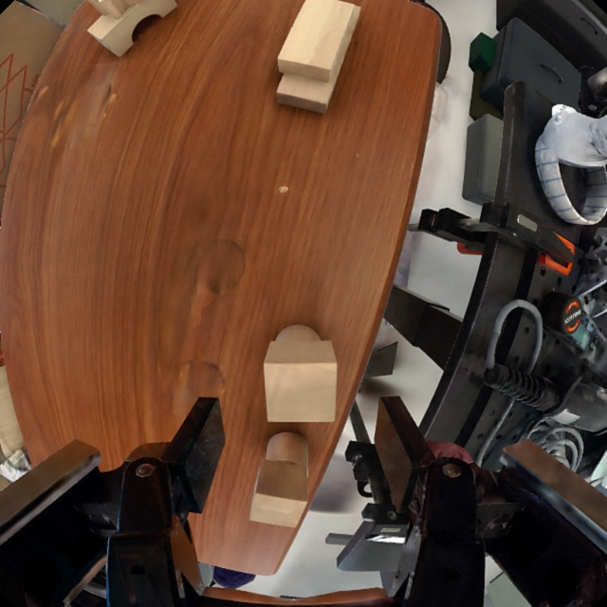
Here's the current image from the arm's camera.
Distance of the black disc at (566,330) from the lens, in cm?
16cm

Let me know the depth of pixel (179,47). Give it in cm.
13cm

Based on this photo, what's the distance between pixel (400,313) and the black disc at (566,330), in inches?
16in

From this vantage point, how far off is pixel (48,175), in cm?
15cm

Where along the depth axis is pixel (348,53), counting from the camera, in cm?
14cm

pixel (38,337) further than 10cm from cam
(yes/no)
yes

